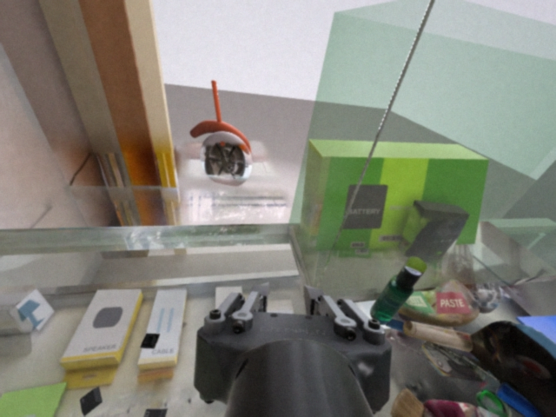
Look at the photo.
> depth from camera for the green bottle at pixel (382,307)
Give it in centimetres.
34.6
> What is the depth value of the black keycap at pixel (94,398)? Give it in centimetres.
24.2
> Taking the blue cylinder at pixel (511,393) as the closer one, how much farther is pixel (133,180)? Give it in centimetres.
98.8
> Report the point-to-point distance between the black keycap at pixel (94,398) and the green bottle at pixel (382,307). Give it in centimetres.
37.3
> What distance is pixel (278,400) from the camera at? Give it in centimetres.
5.7
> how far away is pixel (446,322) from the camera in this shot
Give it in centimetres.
37.0
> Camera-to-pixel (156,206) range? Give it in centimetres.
140.2
